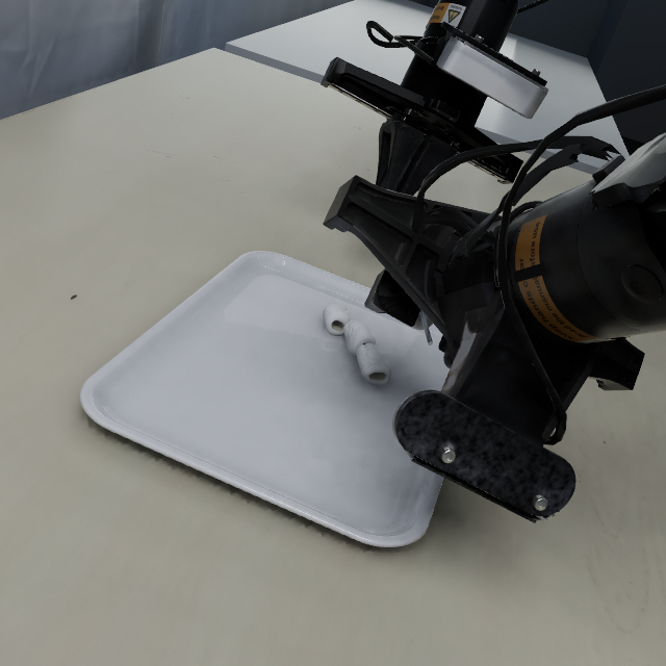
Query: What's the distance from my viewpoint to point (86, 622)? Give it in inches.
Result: In camera coordinates, point (86, 622) has a depth of 12.0 inches.
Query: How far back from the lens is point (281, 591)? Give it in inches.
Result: Point (281, 591) sits 13.6 inches from the camera.
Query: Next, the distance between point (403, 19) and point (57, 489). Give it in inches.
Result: The real-world distance between point (403, 19) and point (57, 489) is approximately 74.1 inches.
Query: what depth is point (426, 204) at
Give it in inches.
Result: As far as I can tell, point (426, 204) is 13.4 inches from the camera.
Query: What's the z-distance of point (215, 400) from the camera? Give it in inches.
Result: The distance from the camera to point (215, 400) is 17.3 inches.
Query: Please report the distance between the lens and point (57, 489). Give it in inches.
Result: From the lens, point (57, 489) is about 14.2 inches away.
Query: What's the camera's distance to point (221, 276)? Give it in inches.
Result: Looking through the camera, point (221, 276) is about 21.6 inches away.
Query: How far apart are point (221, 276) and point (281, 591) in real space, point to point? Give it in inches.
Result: Point (221, 276) and point (281, 591) are 10.3 inches apart.
